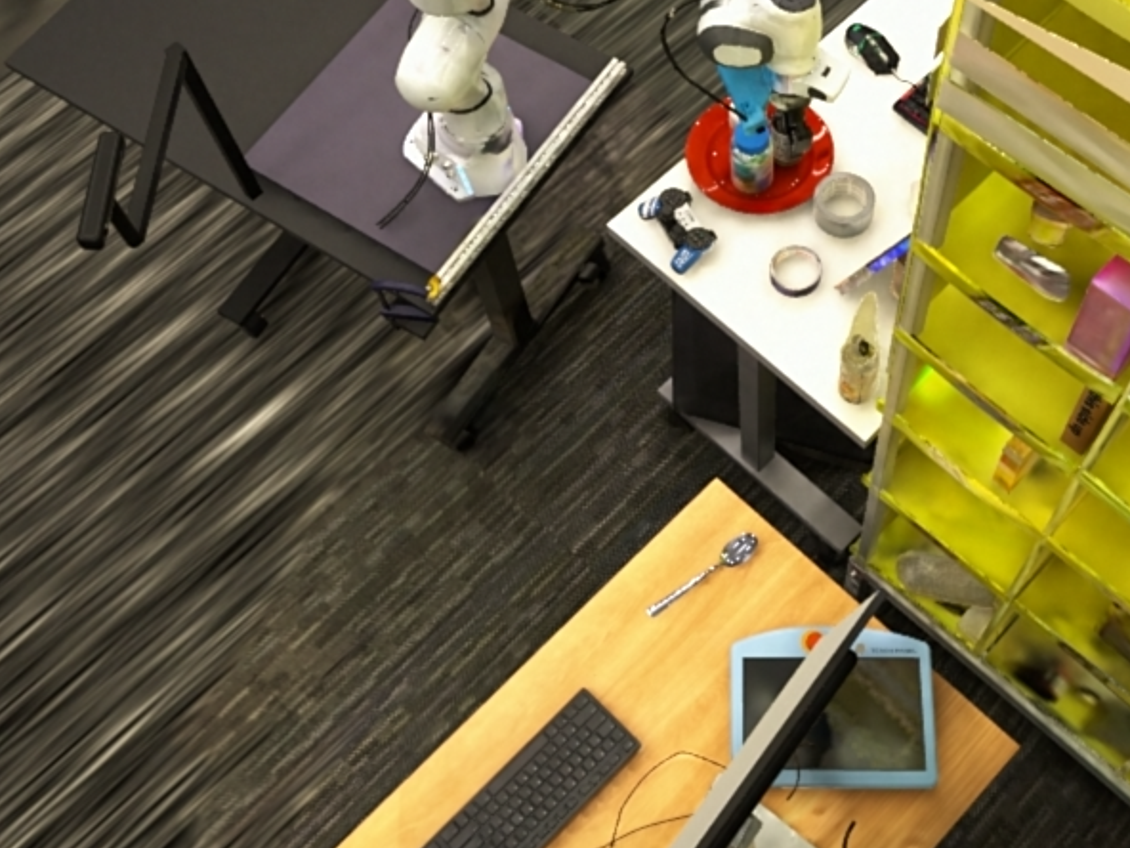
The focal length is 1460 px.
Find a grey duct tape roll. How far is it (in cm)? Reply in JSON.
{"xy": [837, 224], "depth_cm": 244.6}
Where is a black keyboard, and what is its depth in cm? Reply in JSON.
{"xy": [552, 782], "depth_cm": 209.2}
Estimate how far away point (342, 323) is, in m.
3.27
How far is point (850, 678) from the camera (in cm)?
212.6
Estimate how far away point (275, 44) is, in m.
2.69
